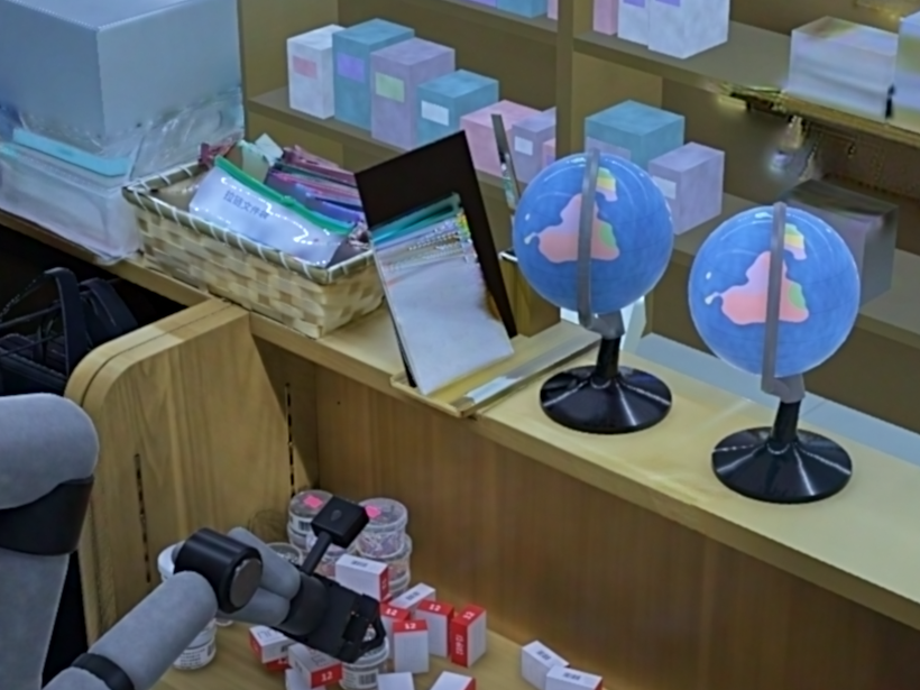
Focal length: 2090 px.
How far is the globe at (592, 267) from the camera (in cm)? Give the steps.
Actual size ≈ 26.3 cm
Opposite edges: (592, 146), (592, 433)
Apparent size = 433 - 146 = 287 px
Depth = focal length * actual size / apparent size = 2090 * 26.3 / 287 = 191.5 cm
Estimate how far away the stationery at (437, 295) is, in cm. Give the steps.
Actual size ≈ 16.7 cm
Opposite edges: (408, 211), (466, 376)
Apparent size = sqrt((466 - 408)^2 + (376 - 211)^2) = 175 px
Depth = focal length * actual size / apparent size = 2090 * 16.7 / 175 = 199.4 cm
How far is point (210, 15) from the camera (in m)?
2.223
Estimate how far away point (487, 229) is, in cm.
204.0
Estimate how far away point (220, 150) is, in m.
2.290
